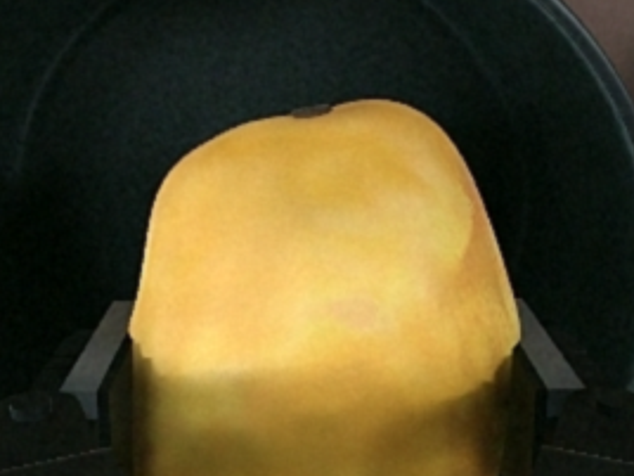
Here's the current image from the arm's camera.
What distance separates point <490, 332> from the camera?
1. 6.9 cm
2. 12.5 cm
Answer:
2
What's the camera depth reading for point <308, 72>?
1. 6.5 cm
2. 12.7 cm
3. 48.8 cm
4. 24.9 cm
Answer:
4
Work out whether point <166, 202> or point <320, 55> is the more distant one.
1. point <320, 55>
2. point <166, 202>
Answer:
1
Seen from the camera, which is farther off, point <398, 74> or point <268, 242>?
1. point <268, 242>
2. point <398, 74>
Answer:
2
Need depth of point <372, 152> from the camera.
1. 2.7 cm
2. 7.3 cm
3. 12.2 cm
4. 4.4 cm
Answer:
3
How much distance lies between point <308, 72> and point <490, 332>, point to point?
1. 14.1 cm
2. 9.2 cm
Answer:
1
